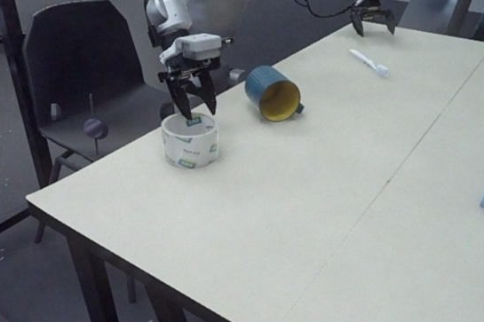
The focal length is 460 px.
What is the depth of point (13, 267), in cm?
163.0
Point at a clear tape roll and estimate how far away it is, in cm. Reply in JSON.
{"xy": [178, 139], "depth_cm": 68.9}
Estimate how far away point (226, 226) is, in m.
0.600
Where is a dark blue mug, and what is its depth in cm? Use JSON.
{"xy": [285, 101], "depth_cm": 88.4}
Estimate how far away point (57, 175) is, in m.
1.504
